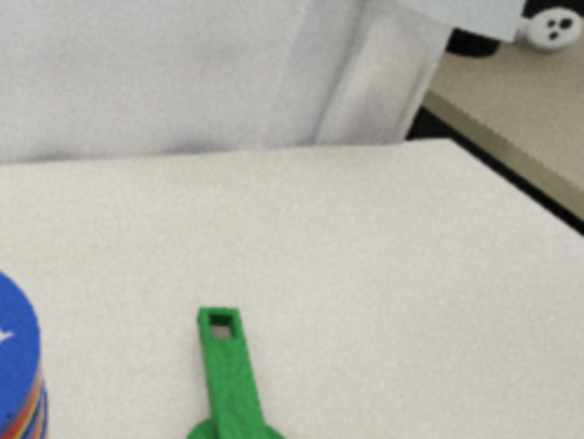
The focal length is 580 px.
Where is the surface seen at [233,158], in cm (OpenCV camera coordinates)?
(-7.7, -6.8, 70.0)

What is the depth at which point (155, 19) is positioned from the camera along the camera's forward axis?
0.58m

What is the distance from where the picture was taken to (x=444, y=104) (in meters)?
0.96

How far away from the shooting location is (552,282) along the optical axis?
0.62 metres

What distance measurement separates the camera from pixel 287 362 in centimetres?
45.0

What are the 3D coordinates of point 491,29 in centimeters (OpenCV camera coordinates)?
(16.8, -18.1, 72.1)

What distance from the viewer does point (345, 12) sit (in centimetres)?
68.2

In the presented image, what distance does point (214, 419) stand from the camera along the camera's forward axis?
1.200 feet

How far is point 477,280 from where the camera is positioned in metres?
0.60

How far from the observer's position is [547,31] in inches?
45.92

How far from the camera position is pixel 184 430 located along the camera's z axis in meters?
0.37

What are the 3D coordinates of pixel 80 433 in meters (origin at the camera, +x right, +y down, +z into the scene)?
(-0.133, 0.138, 0.343)
